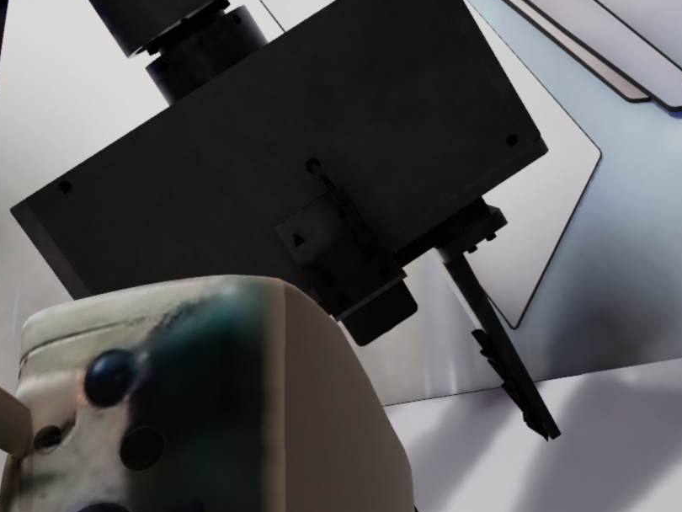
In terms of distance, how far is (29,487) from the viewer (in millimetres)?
237

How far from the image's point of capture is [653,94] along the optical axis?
1.629 ft

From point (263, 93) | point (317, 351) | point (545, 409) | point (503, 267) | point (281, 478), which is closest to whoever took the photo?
point (281, 478)

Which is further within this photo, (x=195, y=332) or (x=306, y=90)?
(x=306, y=90)

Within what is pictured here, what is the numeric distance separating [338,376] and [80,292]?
140mm

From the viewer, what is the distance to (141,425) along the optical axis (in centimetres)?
23.4

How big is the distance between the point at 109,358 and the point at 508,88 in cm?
19.8

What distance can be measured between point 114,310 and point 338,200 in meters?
0.140

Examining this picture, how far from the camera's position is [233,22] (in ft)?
1.251

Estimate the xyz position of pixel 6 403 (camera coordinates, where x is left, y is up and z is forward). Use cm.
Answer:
(7.0, -3.1, 23.9)

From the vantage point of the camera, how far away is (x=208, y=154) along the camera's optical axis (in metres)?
0.380

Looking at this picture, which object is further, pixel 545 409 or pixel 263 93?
pixel 545 409

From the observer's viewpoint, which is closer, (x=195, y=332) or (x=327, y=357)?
(x=195, y=332)

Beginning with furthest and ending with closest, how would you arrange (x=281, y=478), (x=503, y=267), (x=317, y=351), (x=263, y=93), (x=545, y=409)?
(x=503, y=267)
(x=545, y=409)
(x=263, y=93)
(x=317, y=351)
(x=281, y=478)

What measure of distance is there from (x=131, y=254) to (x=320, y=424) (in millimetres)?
149

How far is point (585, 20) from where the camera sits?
0.528m

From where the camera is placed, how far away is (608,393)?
0.438 m

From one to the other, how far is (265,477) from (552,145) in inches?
12.31

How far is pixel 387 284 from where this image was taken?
1.177 ft

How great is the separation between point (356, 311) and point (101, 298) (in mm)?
122

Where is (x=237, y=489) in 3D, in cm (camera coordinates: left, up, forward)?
(2.1, -4.7, 22.5)

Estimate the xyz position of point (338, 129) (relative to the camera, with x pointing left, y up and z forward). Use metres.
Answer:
(0.001, 0.043, 0.384)

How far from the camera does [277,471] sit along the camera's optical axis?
230mm
